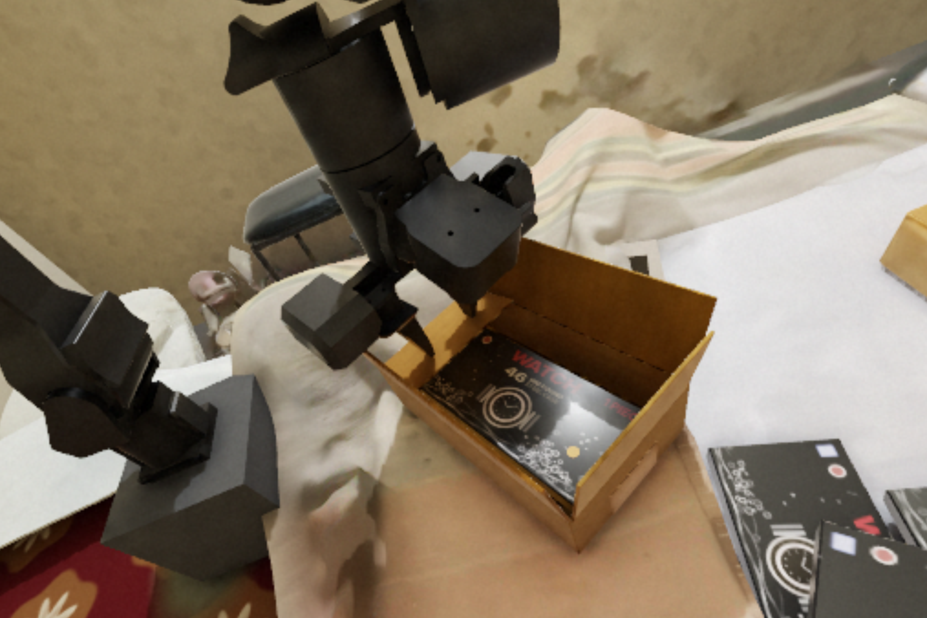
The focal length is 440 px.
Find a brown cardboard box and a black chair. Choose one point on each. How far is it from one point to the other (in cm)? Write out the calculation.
Brown cardboard box: pixel (558, 291), depth ≈ 30.9 cm
Black chair: pixel (282, 216), depth ≈ 110.7 cm
Difference in the image plane ≈ 56.3 cm
Depth difference = 110.7 - 30.9 = 79.8 cm
Total distance = √(difference in the image plane² + depth difference²) = √(56.3² + 79.8²) = 97.7 cm
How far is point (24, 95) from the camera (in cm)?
119.4
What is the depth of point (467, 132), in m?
1.391
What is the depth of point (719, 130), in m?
1.421
